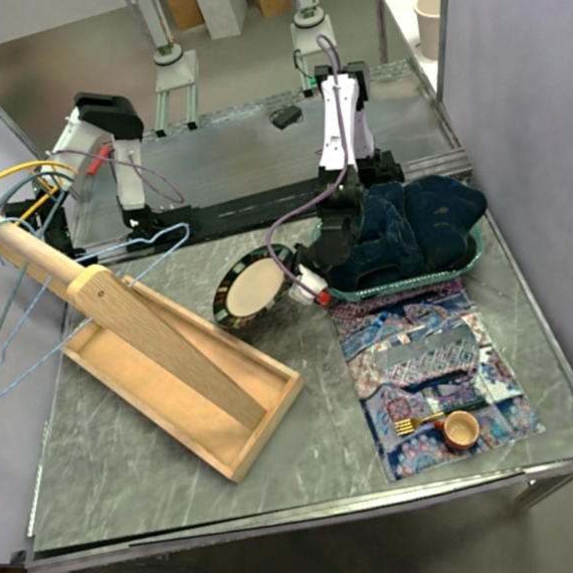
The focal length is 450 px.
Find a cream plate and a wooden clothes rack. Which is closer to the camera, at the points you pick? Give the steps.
Cream plate: pixel (241, 296), depth ≈ 103.1 cm
Wooden clothes rack: pixel (218, 369), depth ≈ 70.1 cm
Compare the depths: 70.1 < 103.1
Closer: wooden clothes rack
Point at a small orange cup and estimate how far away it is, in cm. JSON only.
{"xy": [465, 437], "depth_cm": 84.6}
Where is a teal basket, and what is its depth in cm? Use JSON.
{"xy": [440, 276], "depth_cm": 94.3}
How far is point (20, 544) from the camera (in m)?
0.92
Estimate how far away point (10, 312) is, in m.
1.04
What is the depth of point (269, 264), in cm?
104.3
